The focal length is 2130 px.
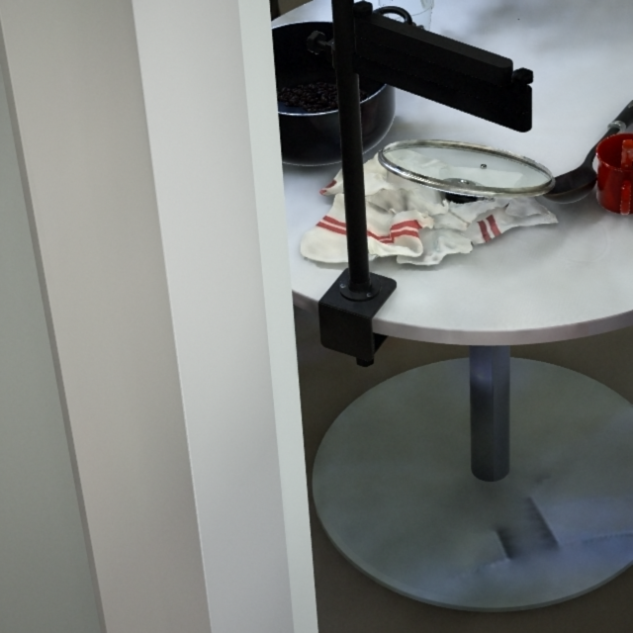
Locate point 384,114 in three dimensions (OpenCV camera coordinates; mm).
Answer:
(97, -290, 3062)

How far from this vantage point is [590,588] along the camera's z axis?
11.112 ft

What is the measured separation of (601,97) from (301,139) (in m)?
0.476

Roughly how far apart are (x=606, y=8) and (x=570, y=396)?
2.361ft

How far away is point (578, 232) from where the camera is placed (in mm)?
2928

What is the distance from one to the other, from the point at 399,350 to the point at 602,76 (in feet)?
2.724

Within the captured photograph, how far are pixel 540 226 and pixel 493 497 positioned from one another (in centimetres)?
72.2

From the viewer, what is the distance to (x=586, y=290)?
2.834 m

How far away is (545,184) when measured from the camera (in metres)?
2.912

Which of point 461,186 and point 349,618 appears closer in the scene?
point 461,186

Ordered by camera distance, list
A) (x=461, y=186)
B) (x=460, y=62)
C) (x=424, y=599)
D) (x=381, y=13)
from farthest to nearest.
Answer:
(x=424, y=599) → (x=381, y=13) → (x=461, y=186) → (x=460, y=62)

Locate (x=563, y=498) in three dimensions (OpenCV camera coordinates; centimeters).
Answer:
(40.7, 30.1, 352.0)

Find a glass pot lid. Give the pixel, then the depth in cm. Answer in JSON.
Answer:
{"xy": [495, 179], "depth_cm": 299.5}

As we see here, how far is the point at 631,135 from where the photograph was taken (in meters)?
2.959

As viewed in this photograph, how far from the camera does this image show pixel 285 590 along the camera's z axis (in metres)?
1.493

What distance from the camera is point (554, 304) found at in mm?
2816

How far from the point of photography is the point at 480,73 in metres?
2.480

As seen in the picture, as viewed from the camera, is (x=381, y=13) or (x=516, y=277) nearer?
(x=516, y=277)
